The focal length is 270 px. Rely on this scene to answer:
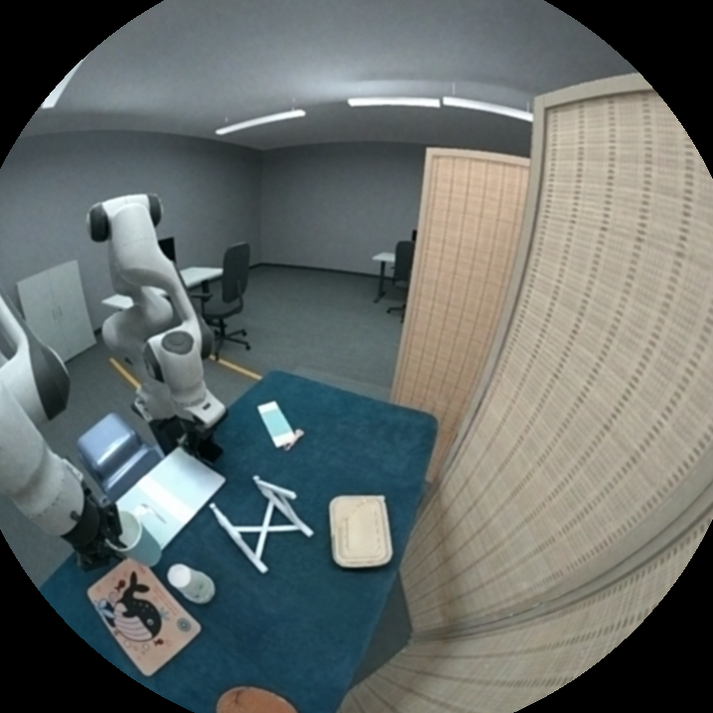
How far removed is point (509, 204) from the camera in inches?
29.51

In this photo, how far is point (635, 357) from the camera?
212 millimetres

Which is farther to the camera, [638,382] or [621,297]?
[621,297]

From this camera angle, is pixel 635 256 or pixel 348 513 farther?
pixel 348 513

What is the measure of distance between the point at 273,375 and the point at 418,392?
2.231ft

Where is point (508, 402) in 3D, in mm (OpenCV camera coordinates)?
(301, 92, 482)

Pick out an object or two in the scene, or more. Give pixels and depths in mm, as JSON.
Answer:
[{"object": "light blue mug", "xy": [136, 537], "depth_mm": 312}, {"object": "folding stand", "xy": [237, 535], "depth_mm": 386}]

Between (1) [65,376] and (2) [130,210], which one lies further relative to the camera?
(2) [130,210]

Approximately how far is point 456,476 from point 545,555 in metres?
0.36

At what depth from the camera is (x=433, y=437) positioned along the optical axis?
841 millimetres

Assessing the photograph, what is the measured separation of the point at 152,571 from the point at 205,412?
425 millimetres

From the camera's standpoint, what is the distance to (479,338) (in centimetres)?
101.6

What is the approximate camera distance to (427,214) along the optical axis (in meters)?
0.94

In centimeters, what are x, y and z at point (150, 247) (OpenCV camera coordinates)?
(-44.2, -23.1, 43.6)

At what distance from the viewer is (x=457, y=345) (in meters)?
1.08

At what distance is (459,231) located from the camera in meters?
0.90

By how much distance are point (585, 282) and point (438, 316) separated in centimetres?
80.1

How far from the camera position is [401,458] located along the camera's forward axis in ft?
2.50
